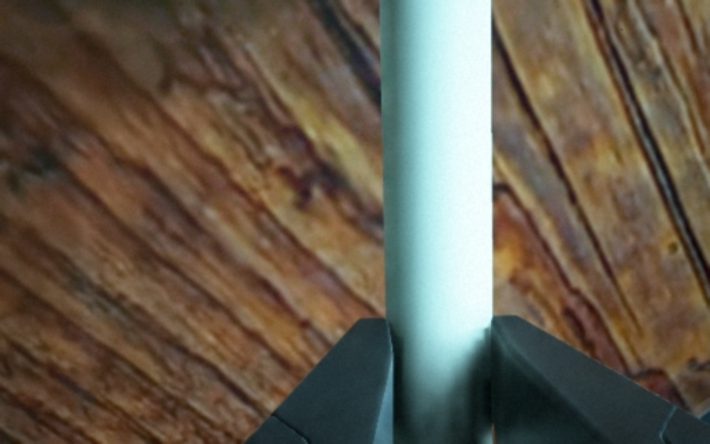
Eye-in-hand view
Input: How much farther into the scene does the surface at column 247, row 110 lie than the surface at column 387, row 372? Report lengths in cm. Round it. Leave out the unit.
Output: 22
Input: Could you estimate how far the surface at column 513, row 242 is from the camera? Report lengths in cm. Round it. Leave out the unit.
Output: 37
Input: How far does the surface at column 513, row 242 sit from the surface at column 22, row 387? Report lengths in cm. Round it. Leave out the unit.
Output: 22
